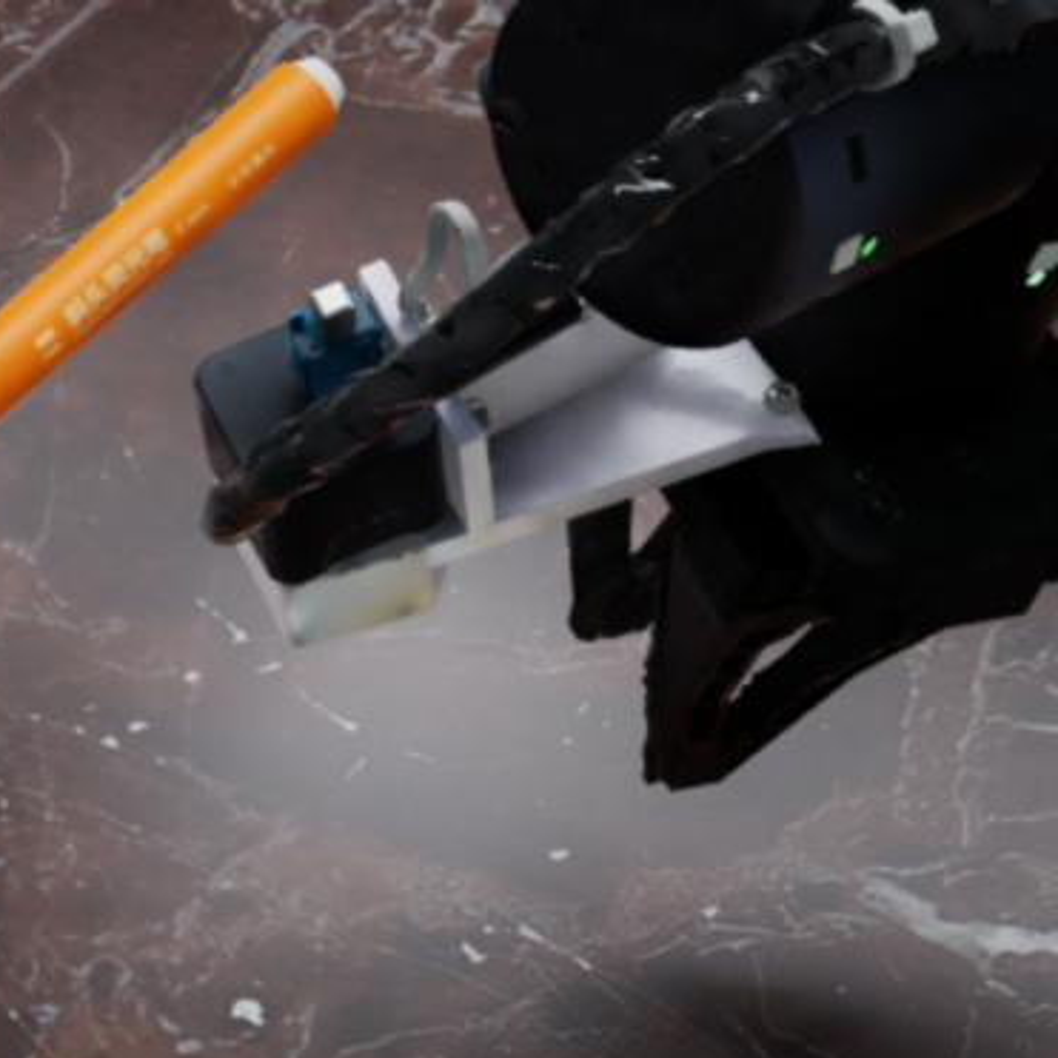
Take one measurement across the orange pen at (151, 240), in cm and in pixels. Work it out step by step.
Actual size ≈ 1.4 cm
Opposite edges: (121, 205), (173, 264)
Apparent size = √((173 - 121)² + (264 - 205)²) = 79 px
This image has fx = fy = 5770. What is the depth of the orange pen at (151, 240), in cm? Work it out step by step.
Depth = focal length × actual size / apparent size = 5770 × 1.4 / 79 = 102.3 cm
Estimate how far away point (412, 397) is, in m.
0.772
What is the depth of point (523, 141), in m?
0.835
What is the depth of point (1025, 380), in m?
0.938
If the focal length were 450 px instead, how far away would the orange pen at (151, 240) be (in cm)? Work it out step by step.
Depth = focal length × actual size / apparent size = 450 × 1.4 / 79 = 8.0 cm
